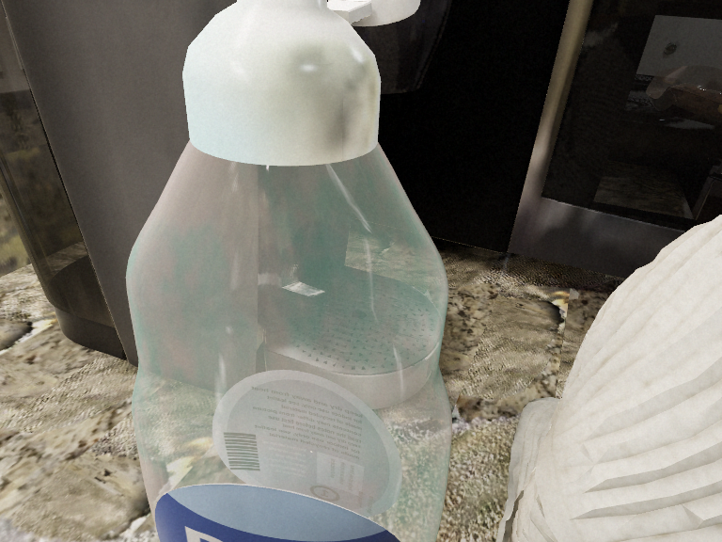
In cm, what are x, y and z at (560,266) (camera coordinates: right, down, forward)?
(20.5, -0.4, 48.2)

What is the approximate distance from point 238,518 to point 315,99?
0.103m

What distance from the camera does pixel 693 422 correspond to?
9.6 cm

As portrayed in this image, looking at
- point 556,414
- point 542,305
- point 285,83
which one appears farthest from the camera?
point 542,305

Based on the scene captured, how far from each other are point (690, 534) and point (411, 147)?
38.5 cm

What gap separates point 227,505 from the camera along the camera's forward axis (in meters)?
0.117

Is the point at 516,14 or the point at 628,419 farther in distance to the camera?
the point at 516,14

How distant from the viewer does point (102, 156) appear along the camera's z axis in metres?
0.231

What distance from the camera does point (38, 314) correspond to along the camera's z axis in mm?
369

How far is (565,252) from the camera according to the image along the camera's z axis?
0.419 m

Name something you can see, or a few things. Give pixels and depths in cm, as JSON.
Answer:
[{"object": "clear bottle", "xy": [333, 329], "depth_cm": 8.6}]

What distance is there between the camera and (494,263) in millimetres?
482

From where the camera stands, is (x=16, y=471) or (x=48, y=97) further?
(x=16, y=471)

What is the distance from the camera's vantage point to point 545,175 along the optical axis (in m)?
0.395

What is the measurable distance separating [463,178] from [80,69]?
316mm

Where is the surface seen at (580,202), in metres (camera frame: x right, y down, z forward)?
(0.185, -0.058, 0.396)

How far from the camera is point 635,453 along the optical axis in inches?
3.99
